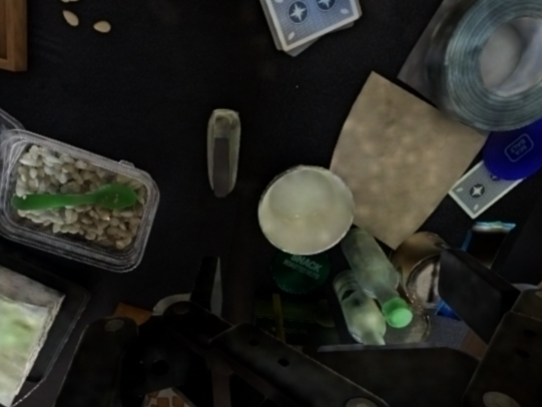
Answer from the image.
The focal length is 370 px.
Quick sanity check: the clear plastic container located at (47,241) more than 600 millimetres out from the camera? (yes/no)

No

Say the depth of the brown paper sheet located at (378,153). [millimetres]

485 millimetres

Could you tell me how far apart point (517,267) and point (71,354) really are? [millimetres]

967 millimetres

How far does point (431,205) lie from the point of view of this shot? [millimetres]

517 millimetres

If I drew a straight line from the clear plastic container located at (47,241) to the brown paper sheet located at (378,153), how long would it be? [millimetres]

435 millimetres

